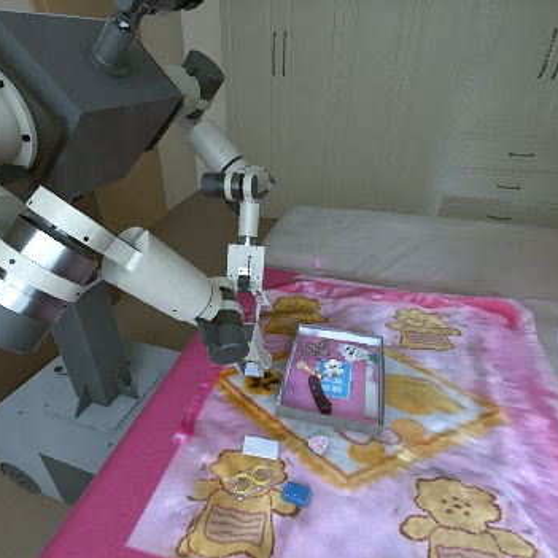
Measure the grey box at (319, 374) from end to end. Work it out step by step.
Physical size ≈ 24.9 cm
Endpoints: (284, 367), (384, 387)
Size in the image = √((384 − 284)² + (387 − 367)²) = 102 px
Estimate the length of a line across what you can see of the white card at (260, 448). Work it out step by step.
Physical size ≈ 8.6 cm
Endpoints: (240, 444), (281, 452)
Size in the image = √((281 − 240)² + (452 − 444)²) = 42 px
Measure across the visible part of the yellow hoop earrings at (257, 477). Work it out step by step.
Physical size ≈ 8.8 cm
Endpoints: (230, 490), (273, 471)
Size in the image = √((273 − 230)² + (490 − 471)²) = 47 px
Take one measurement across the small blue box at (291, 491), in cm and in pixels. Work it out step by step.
Physical size ≈ 5.7 cm
Endpoints: (281, 488), (311, 499)
Size in the image = √((311 − 281)² + (499 − 488)²) = 32 px
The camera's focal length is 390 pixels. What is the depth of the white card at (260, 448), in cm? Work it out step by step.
Distance = focal length × physical size / size in the image = 390 × 8.6 / 42 = 79.9 cm
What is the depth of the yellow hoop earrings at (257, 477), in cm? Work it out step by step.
Distance = focal length × physical size / size in the image = 390 × 8.8 / 47 = 73.0 cm
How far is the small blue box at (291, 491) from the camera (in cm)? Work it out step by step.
Distance = focal length × physical size / size in the image = 390 × 5.7 / 32 = 69.5 cm
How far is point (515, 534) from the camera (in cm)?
66.0
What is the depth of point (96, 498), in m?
0.72
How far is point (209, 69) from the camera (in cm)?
100.0
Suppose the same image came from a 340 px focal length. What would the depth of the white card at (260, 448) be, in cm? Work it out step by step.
Distance = focal length × physical size / size in the image = 340 × 8.6 / 42 = 69.6 cm
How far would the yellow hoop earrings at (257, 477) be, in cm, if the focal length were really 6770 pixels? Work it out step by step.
Distance = focal length × physical size / size in the image = 6770 × 8.8 / 47 = 1267.6 cm
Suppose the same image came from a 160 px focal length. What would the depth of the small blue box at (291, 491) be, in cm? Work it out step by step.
Distance = focal length × physical size / size in the image = 160 × 5.7 / 32 = 28.5 cm
